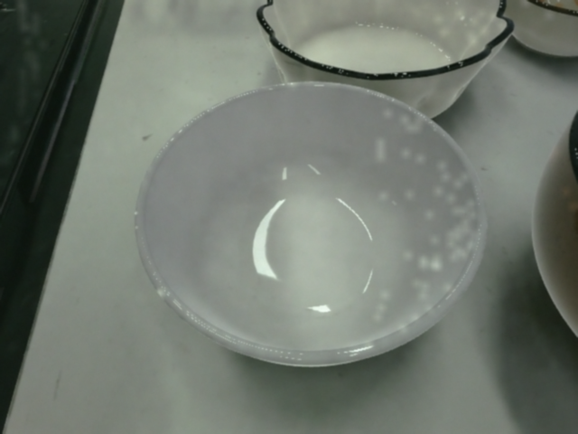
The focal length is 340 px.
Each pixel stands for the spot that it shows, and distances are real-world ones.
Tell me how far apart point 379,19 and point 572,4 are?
14.4cm

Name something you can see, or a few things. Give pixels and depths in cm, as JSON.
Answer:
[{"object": "plain white round bowl", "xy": [362, 193], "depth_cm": 15.9}]

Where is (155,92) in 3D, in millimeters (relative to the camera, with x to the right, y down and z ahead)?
(-91, -85, 236)

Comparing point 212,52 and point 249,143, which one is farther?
point 212,52

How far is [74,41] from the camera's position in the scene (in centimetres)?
28.8

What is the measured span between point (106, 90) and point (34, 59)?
0.272ft

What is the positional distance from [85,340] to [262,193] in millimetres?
96

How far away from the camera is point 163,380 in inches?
5.13

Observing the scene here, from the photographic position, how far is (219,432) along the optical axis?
12.0 cm

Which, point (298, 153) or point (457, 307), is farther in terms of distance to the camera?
point (298, 153)

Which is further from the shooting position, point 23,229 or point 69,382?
point 23,229

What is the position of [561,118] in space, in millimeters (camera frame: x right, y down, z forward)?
(161, -58, 204)

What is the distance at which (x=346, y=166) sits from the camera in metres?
0.162

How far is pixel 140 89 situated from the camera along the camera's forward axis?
23.8 cm

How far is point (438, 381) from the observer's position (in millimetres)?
126

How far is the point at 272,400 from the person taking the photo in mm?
125

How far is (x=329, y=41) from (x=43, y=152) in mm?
209

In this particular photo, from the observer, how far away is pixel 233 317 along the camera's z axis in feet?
0.406
